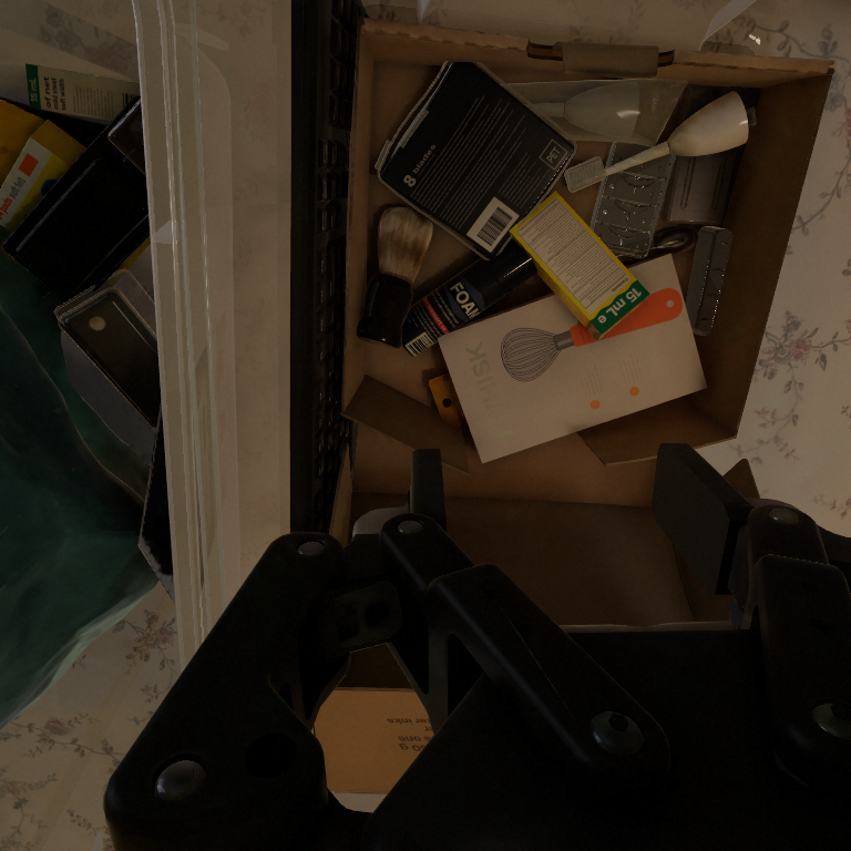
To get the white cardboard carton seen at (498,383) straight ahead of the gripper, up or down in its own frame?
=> Down.
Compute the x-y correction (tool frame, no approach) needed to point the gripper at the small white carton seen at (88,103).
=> Left by 24.3 cm, then up by 11.8 cm.
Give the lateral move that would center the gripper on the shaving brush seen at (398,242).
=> Left by 4.3 cm.
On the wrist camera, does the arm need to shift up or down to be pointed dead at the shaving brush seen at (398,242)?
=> Up.
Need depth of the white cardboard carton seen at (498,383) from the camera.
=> About 51.0 cm.
